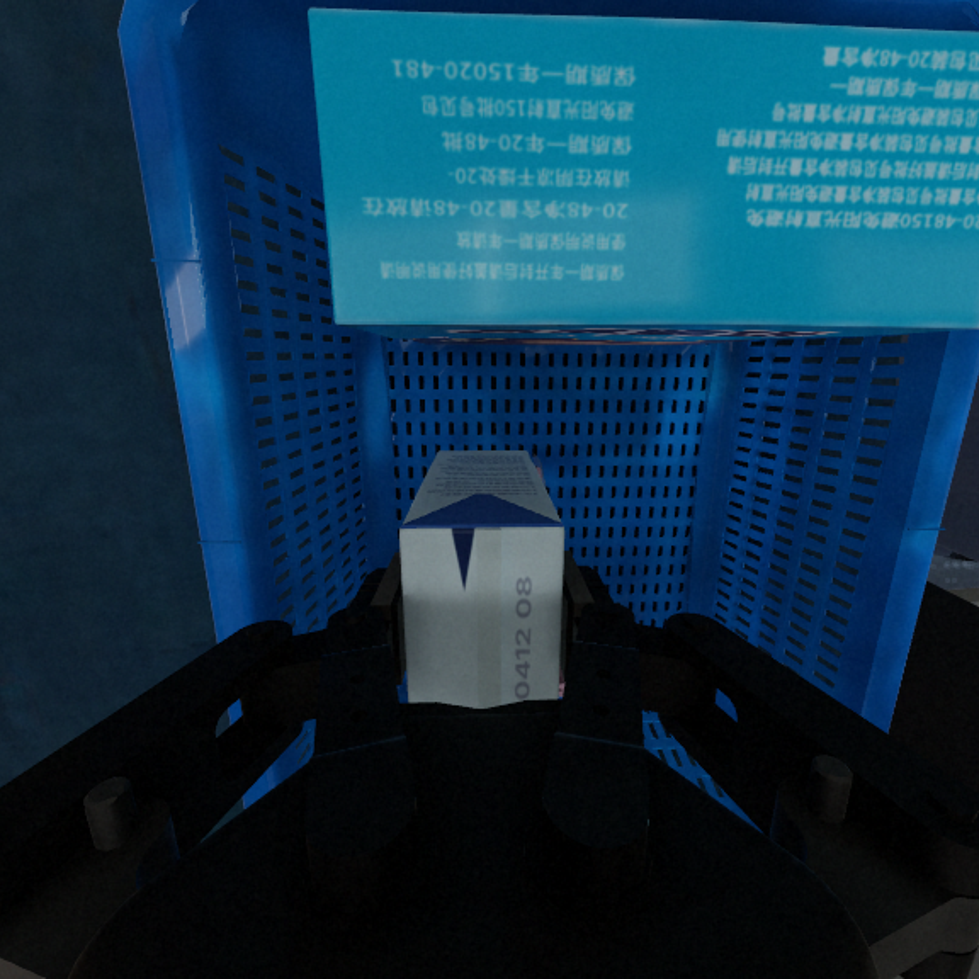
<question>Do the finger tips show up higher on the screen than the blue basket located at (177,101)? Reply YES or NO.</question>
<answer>NO</answer>
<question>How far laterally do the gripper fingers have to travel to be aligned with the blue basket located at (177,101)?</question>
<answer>8.3 cm to the left</answer>
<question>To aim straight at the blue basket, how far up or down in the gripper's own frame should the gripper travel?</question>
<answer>13.7 cm up</answer>
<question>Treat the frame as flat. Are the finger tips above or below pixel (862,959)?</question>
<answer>above</answer>
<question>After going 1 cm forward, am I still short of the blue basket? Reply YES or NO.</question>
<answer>YES</answer>
